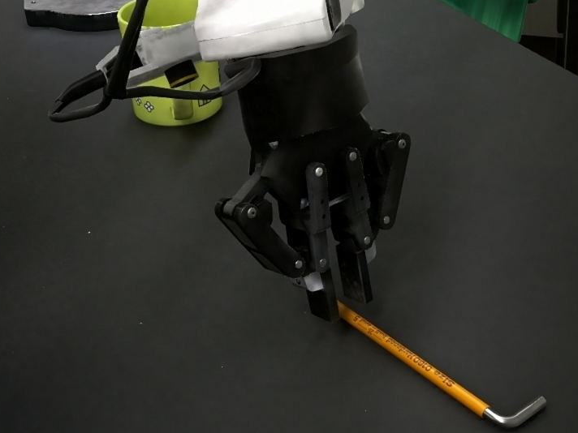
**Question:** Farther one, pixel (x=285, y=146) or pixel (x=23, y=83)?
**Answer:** pixel (x=23, y=83)

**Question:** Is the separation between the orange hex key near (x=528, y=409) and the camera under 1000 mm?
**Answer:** yes

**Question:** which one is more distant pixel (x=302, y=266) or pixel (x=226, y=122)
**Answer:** pixel (x=226, y=122)

